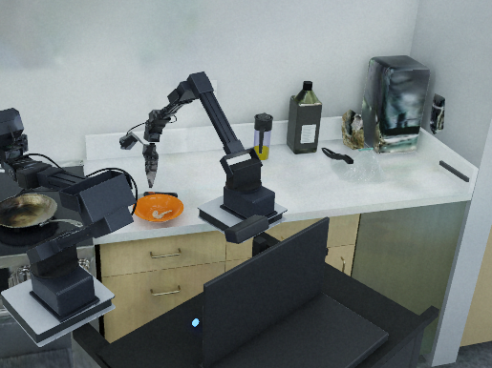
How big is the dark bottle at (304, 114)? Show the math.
True size ≈ 26.9 cm
Opposite edges: (301, 154), (307, 90)
Size in pixels = sqrt((307 - 301)^2 + (154 - 90)^2) = 64 px
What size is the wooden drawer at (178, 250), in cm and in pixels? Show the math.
True size ≈ 42.4 cm
Opposite edges: (100, 260), (225, 245)
Size in pixels = sqrt((225 - 100)^2 + (260 - 245)^2) = 126 px
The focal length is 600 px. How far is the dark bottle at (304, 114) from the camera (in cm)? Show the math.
Depth = focal length * true size / size in pixels = 600 * 26.9 / 64 = 252.2 cm
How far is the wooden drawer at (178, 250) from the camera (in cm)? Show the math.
Depth = focal length * true size / size in pixels = 600 * 42.4 / 126 = 201.9 cm
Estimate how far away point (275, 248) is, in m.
1.204
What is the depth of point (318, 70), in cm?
250.7
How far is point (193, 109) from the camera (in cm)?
243.2
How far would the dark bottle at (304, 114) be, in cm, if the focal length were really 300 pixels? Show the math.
Depth = focal length * true size / size in pixels = 300 * 26.9 / 64 = 126.1 cm
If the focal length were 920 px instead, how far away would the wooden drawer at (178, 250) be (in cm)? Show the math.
Depth = focal length * true size / size in pixels = 920 * 42.4 / 126 = 309.6 cm
